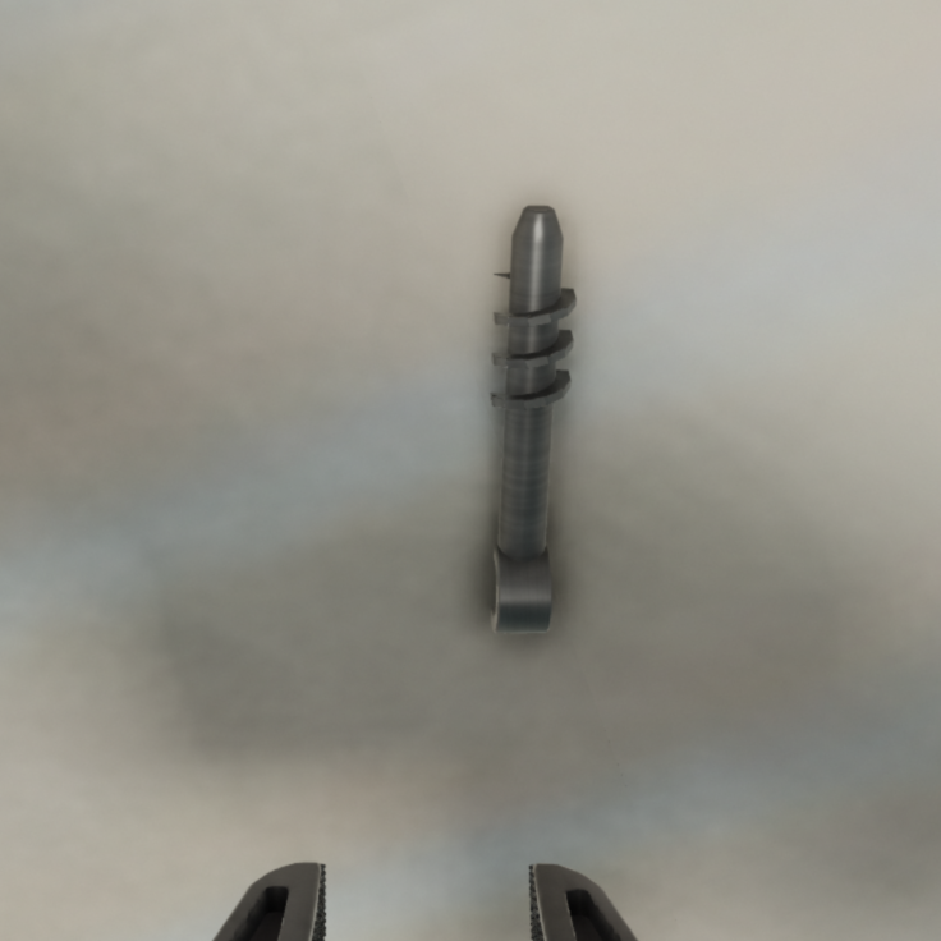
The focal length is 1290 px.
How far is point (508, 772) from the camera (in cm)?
20.9
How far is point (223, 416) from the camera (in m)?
0.183
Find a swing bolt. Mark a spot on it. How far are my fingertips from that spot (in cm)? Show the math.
Where the fingertips would meet: pixel (429, 900), depth ≈ 16.2 cm
Swing bolt: pixel (532, 398), depth ≈ 17.7 cm
Forward = object depth − fingertip depth = 17.7 − 16.2 = 1.5 cm
Right of the fingertips ≈ 1.4 cm
Down from the fingertips ≈ -6.3 cm
Distance = √(forward² + right² + down²) = √(1.5² + 1.4² + (-6.3)²) = 6.6 cm
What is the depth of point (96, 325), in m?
0.177
